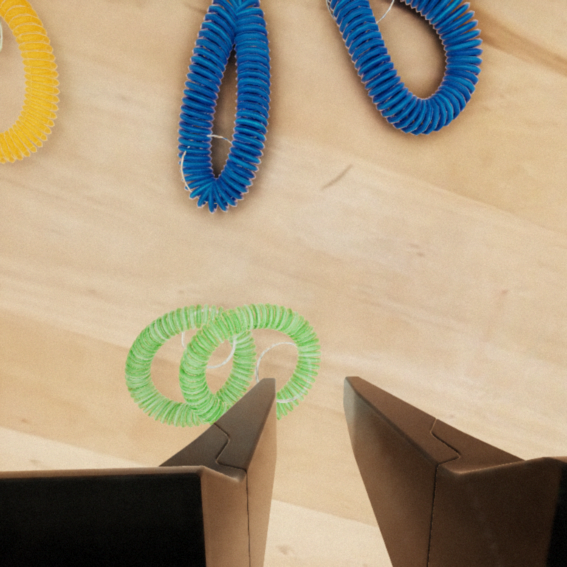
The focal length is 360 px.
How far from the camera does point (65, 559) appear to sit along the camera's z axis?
0.116 feet

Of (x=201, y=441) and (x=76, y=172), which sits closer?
(x=201, y=441)

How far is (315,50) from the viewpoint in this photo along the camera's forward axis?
11.5cm

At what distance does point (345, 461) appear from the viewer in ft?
0.488

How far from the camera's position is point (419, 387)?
142mm

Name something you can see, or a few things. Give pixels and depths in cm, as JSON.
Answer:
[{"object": "blue coiled ring", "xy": [224, 32], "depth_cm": 10.5}, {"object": "yellow-orange coiled ring", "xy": [34, 103], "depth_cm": 10.8}, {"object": "green coiled ring", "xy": [300, 328], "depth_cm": 12.4}]

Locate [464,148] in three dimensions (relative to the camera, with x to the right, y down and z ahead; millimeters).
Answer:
(62, -47, 123)

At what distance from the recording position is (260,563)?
71 millimetres

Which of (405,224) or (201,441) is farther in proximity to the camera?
(405,224)

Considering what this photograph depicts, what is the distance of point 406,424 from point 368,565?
13.3cm

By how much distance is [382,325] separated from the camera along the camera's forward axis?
5.36 inches

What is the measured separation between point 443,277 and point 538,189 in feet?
0.146

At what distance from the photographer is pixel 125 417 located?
0.141 m

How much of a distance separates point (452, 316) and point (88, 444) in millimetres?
152

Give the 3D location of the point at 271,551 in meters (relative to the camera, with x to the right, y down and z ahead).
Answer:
(-0.005, 0.118, 0.157)

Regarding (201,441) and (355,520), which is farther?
(355,520)

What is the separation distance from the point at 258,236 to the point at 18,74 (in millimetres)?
92

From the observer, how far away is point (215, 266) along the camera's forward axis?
0.129 meters
